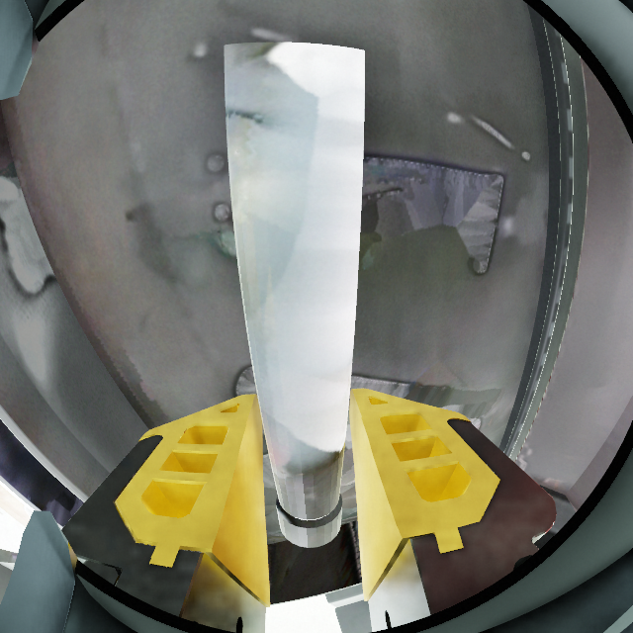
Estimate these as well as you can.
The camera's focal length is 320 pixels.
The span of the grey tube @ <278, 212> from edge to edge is 1.1 inches.
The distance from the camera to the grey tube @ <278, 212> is 2.7 inches.
